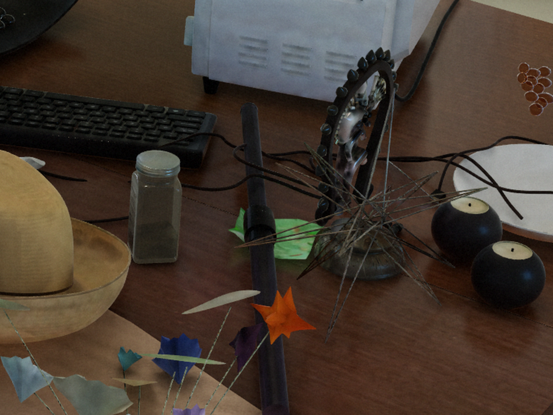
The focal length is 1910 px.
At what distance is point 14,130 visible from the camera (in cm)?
208.9

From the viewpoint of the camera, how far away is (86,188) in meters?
2.027

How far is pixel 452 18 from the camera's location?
2.572 metres

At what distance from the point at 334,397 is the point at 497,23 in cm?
99.2

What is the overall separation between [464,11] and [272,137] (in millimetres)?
528

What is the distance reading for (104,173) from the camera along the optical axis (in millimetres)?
2063

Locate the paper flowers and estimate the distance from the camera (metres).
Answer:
(287,319), 1.540 metres

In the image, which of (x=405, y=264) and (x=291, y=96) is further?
(x=291, y=96)

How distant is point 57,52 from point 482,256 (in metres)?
0.715

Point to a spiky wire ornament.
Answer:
(369,202)

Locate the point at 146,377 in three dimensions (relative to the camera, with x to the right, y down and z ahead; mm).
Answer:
(-116, 152, 1703)

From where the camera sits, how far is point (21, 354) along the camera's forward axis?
5.642 feet

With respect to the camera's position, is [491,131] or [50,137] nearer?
[50,137]

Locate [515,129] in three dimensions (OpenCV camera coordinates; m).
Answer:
(0.283, -0.092, 2.263)

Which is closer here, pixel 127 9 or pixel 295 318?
pixel 295 318

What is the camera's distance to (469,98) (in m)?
2.333

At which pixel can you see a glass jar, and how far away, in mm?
(148,229), 1872 mm

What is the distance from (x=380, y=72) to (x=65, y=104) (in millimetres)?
441

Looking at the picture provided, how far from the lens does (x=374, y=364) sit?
1.759 m

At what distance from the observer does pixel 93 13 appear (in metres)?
2.475

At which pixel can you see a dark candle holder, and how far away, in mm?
(513, 284), 1844 mm

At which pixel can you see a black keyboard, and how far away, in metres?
[36, 114], 2.132 metres
